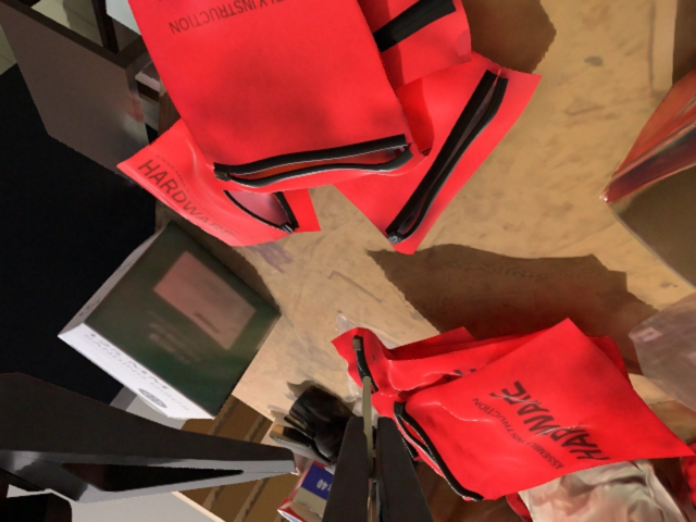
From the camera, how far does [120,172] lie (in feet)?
5.042

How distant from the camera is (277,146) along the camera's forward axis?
287 mm

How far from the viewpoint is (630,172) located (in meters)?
0.190

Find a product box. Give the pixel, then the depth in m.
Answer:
(176, 342), 0.549 m

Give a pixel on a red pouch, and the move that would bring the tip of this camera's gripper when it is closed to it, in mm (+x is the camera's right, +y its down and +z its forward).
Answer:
(421, 373), offset (45, 40, 261)

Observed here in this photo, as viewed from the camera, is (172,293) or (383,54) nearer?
(383,54)

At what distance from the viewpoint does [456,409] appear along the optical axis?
1.237 feet

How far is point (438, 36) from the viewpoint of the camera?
0.754 ft

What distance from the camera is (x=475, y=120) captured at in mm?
255

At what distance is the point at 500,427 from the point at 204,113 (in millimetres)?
274

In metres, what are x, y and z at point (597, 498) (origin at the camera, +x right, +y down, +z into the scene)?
(0.203, 0.194, 0.459)

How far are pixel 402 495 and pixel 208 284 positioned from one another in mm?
508

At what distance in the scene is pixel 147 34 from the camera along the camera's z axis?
0.269 m

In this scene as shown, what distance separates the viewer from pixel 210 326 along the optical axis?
1.874 feet

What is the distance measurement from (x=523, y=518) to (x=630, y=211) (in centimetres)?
49.4

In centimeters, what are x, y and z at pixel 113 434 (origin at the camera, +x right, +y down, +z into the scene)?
(-5.9, 4.4, 14.2)

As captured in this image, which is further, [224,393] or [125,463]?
[224,393]
